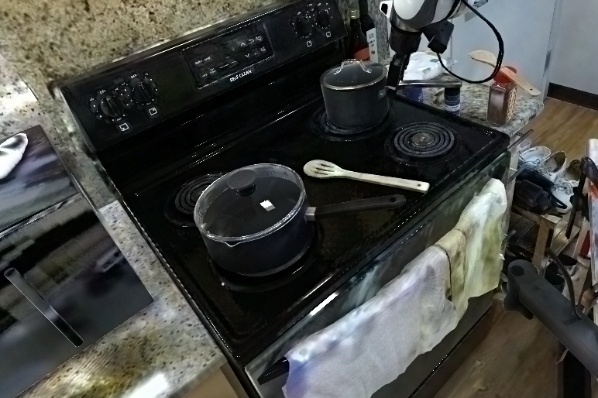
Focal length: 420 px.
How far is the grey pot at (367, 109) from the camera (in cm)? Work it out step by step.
Physical size ≈ 16.9 cm
Edge pixels: (325, 108), (388, 99)
Apparent size = √((388 - 325)² + (108 - 99)²) = 64 px
Depth = focal length · physical size / apparent size = 420 · 16.9 / 64 = 110.9 cm
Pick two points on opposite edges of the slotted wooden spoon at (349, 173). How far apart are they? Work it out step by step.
Physical size ≈ 29.9 cm
Edge pixels: (304, 166), (429, 187)
Apparent size = √((429 - 304)² + (187 - 166)²) = 127 px
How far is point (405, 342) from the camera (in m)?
0.861
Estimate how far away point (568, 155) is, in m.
2.292
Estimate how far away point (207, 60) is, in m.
1.020
